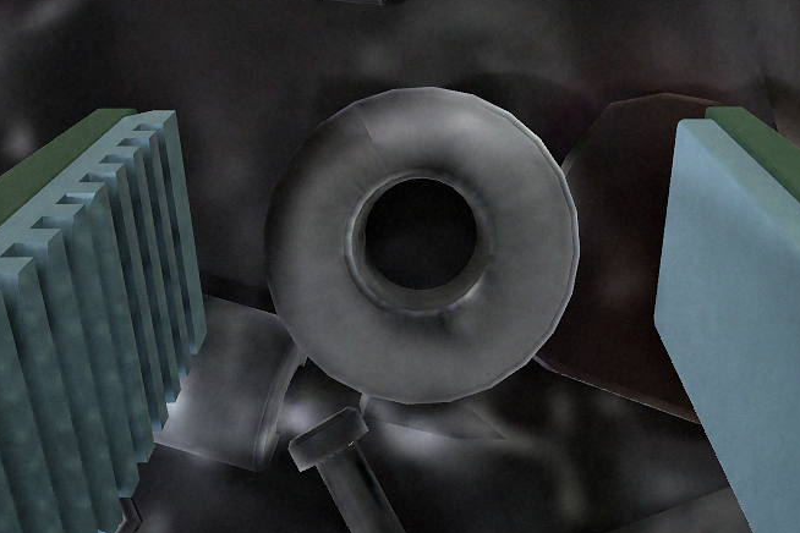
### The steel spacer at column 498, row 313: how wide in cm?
about 3.3 centimetres

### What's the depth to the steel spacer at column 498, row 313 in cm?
about 8.4 centimetres

